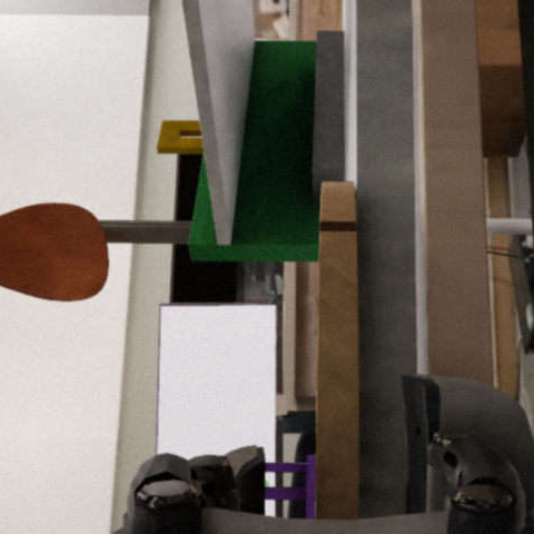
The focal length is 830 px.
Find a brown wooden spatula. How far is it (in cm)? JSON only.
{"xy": [61, 245], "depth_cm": 63.1}
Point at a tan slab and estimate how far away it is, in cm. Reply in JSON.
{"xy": [338, 468], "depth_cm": 19.1}
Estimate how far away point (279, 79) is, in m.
0.625
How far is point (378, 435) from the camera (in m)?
0.226
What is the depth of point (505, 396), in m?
0.160
